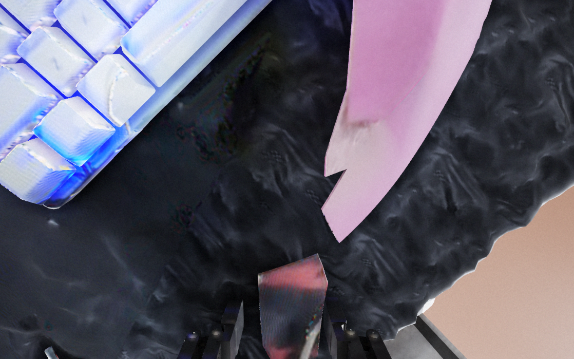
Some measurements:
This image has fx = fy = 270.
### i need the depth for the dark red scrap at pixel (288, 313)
14 centimetres

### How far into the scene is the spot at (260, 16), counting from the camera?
13 centimetres

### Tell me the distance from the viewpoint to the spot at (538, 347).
120 centimetres

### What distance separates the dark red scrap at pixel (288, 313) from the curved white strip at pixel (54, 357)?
12 centimetres

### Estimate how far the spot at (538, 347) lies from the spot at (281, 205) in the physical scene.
172 centimetres

